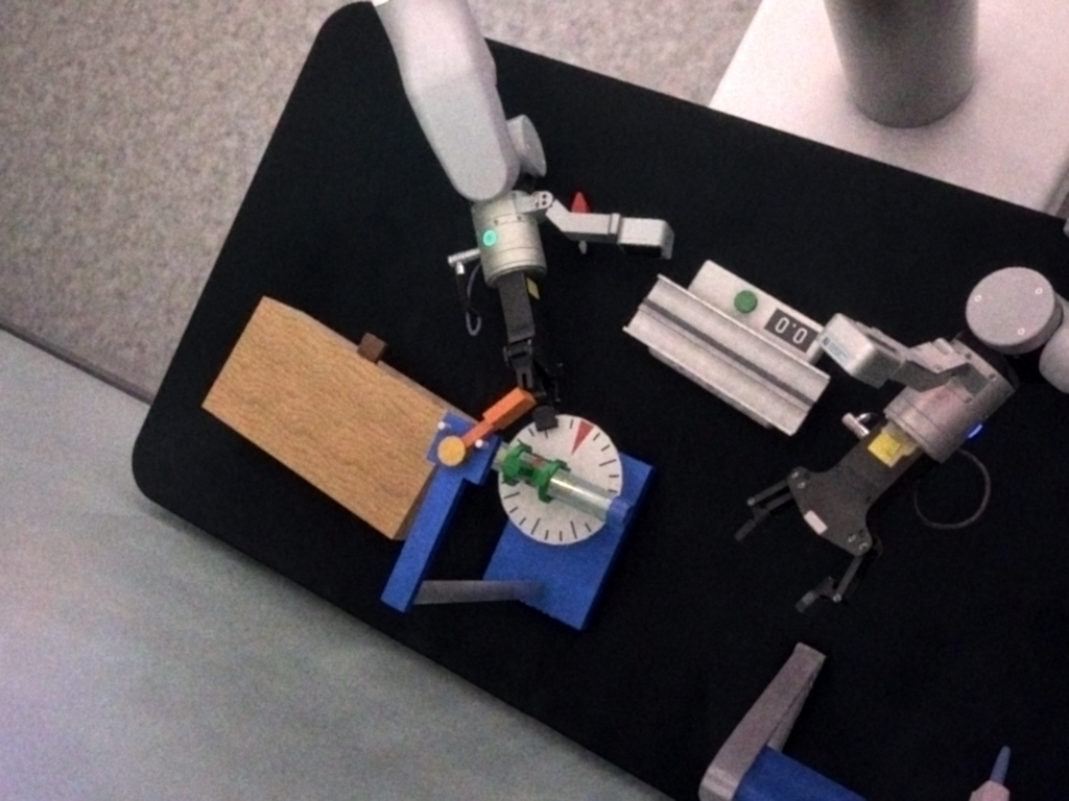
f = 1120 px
Operator: For the balance, is its width over 5.5 cm?
Robot: yes
Operator: How far is the case from me, looking through this camera, in cm? No need to be exact.
Robot: approximately 111 cm
Operator: Longest visible extent of the balance, in cm? No need to be exact.
Robot: approximately 18 cm
